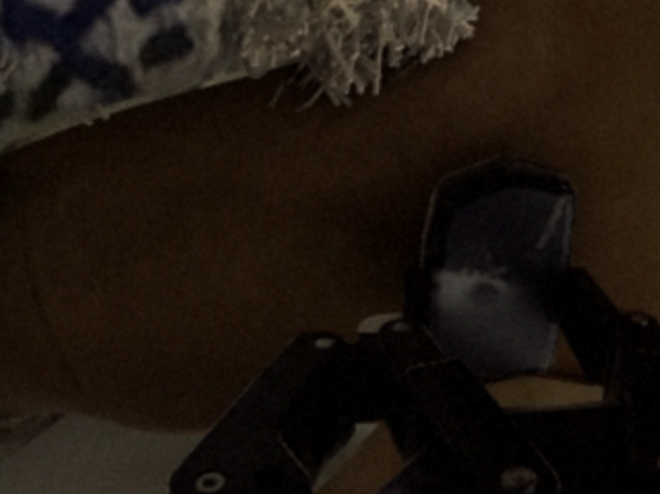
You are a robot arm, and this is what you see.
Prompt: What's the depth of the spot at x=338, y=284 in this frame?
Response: about 206 mm

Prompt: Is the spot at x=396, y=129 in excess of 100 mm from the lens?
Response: yes

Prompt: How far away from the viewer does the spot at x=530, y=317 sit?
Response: about 160 mm

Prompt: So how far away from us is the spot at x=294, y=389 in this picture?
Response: about 102 mm

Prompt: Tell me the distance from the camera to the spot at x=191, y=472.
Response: about 80 mm

